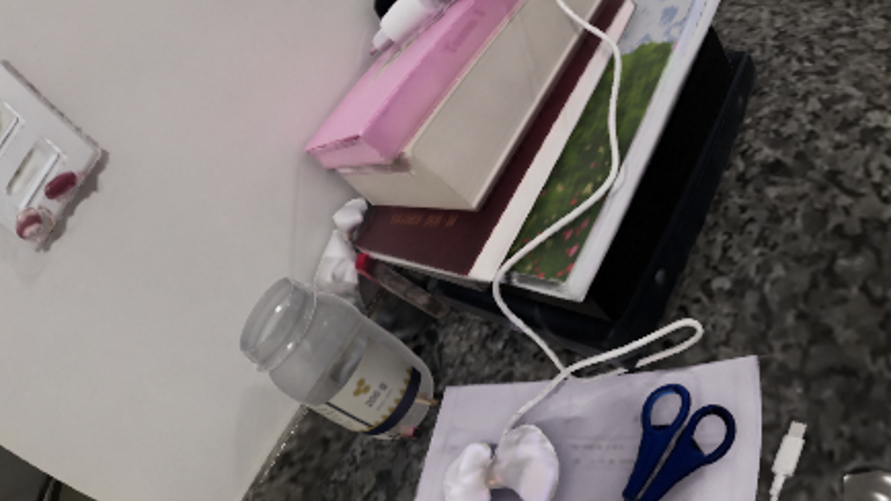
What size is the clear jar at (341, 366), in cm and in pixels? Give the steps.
Actual size ≈ 14.5 cm
Endpoints: (256, 304), (418, 423)
Apparent size = √((418 - 256)² + (423 - 304)²) = 201 px
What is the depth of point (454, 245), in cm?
27.2
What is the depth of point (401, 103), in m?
0.25
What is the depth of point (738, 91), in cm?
29.6
